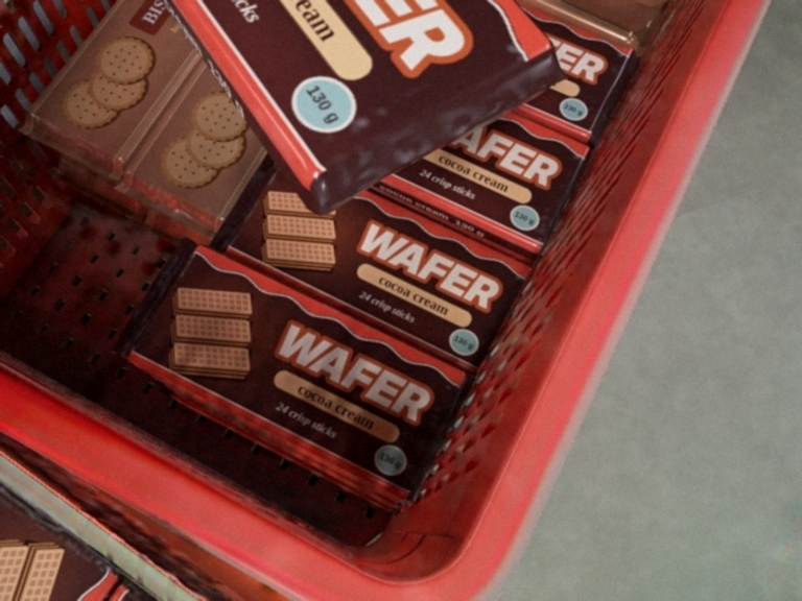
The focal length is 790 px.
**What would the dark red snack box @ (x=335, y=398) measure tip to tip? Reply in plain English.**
I'd say 20.5 cm.

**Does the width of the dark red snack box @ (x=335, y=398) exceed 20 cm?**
no

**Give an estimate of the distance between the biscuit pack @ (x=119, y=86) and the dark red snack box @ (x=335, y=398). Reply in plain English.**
It's about 28.9 cm.

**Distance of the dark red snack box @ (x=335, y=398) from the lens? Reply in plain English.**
Roughly 46.8 cm from the viewpoint.

